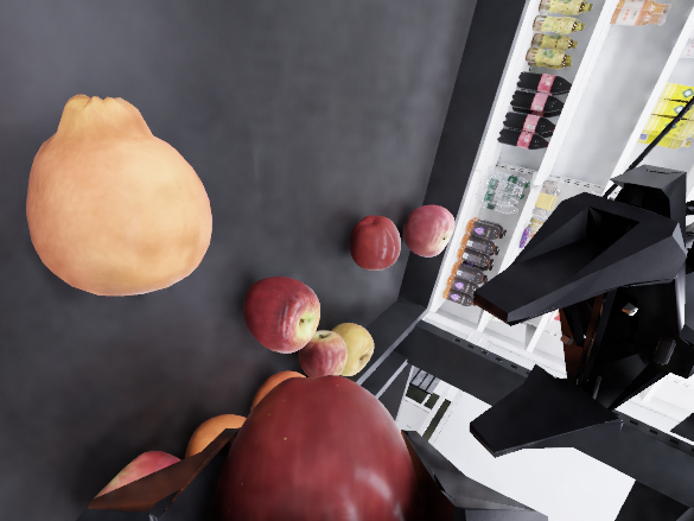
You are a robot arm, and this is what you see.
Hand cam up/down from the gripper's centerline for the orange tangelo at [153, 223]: Up.
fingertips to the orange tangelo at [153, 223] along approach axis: 1.9 in.
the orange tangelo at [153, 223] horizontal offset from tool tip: Left: 3.2 in.
